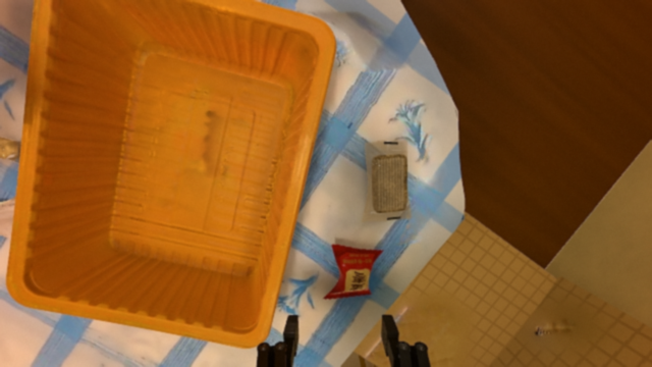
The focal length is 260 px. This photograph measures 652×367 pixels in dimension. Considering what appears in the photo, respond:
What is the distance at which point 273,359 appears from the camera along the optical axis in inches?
6.25

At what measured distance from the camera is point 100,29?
0.712 ft

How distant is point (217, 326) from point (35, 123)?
21.2 cm

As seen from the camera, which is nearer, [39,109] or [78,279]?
[39,109]

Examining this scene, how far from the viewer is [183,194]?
26.9 centimetres

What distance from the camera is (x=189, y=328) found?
0.729 ft

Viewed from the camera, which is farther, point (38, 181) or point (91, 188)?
point (91, 188)

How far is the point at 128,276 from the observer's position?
0.249 m

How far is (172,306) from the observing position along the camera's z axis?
0.234 meters

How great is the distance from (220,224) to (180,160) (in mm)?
77

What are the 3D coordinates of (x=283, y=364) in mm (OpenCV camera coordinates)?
(-24, 101, 145)

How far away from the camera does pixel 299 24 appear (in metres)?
0.195

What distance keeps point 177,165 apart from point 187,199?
0.117ft

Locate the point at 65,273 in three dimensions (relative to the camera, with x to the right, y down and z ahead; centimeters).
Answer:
(-23.4, 8.1, 23.4)

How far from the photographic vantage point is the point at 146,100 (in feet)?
0.844

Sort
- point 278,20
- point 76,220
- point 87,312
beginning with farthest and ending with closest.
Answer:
1. point 76,220
2. point 87,312
3. point 278,20

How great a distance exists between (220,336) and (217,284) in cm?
5.5
